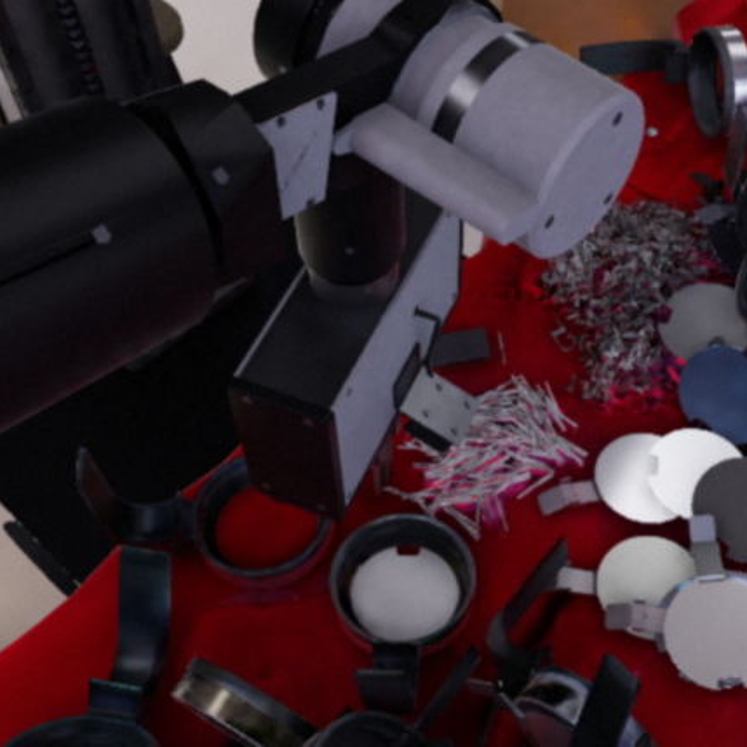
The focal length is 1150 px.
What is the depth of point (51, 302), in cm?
24.4
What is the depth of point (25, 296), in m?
0.239
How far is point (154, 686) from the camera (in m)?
0.537
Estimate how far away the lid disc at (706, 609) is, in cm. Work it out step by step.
True size ≈ 5.0 cm
Endpoints: (663, 637), (746, 585)
Apparent size = √((746 − 663)² + (637 − 585)²) = 98 px
Distance from the camera = focal length × true size / apparent size = 1150 × 5.0 / 98 = 58.7 cm
